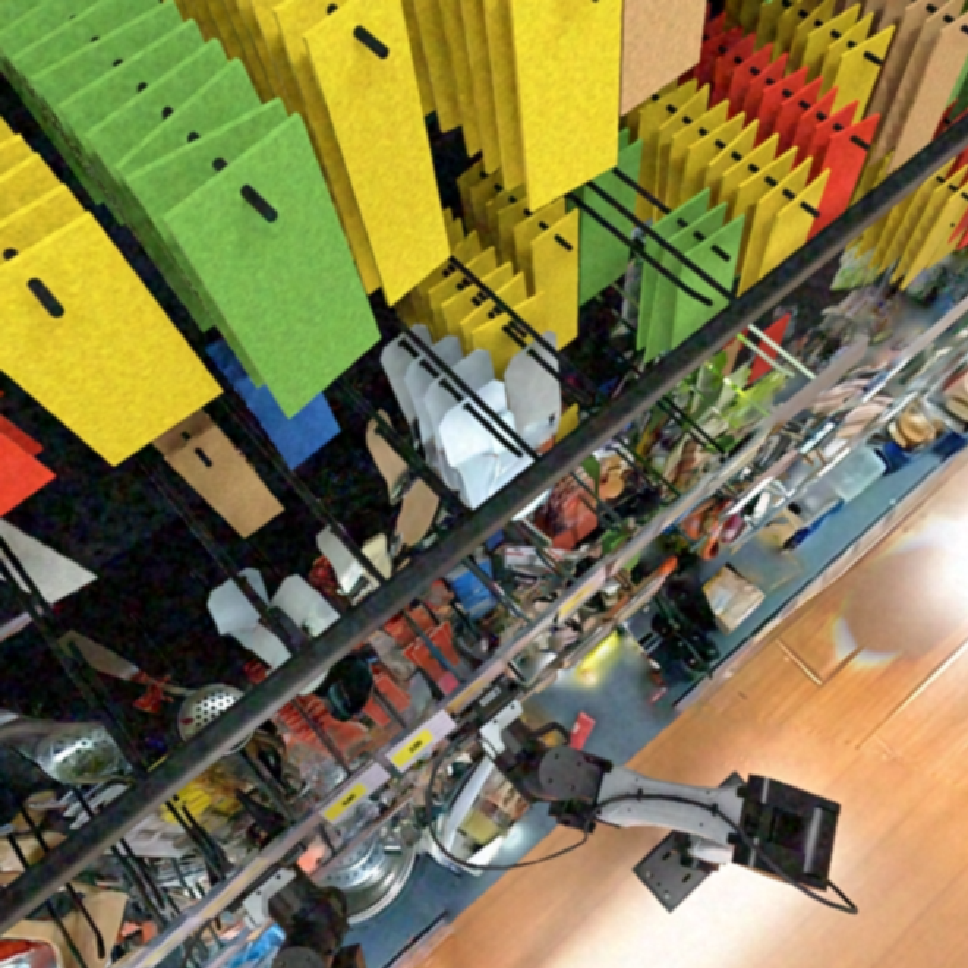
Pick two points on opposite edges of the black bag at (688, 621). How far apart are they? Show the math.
True size ≈ 16.4 cm
Opposite edges: (652, 658), (708, 602)
Size in the image = √((708 - 652)² + (658 - 602)²) = 79 px
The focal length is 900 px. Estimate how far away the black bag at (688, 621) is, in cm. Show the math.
Distance from the camera = focal length · true size / size in the image = 900 · 16.4 / 79 = 186.8 cm
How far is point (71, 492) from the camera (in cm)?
77.8
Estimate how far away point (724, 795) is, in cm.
93.4
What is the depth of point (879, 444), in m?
1.96
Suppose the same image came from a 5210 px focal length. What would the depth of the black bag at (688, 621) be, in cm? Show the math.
Distance from the camera = focal length · true size / size in the image = 5210 · 16.4 / 79 = 1081.6 cm
